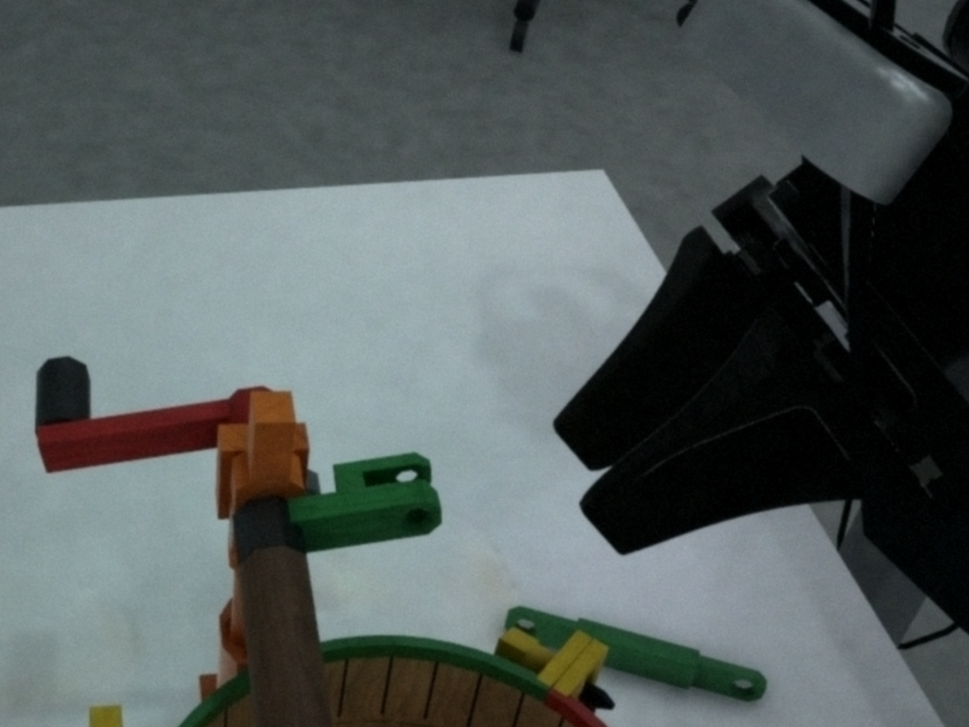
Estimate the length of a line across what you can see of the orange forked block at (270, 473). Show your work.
Real span: about 2.5 cm
Edges: (232, 473), (301, 473)
Span in pixels = 301 - 232 = 69 px
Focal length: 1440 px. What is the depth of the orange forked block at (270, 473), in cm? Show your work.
Depth = focal length * real span / span in pixels = 1440 * 2.5 / 69 = 52.2 cm
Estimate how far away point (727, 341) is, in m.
0.422
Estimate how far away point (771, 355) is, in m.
0.357
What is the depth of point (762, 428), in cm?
38.1
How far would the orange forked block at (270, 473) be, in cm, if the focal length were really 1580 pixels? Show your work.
Depth = focal length * real span / span in pixels = 1580 * 2.5 / 69 = 57.2 cm
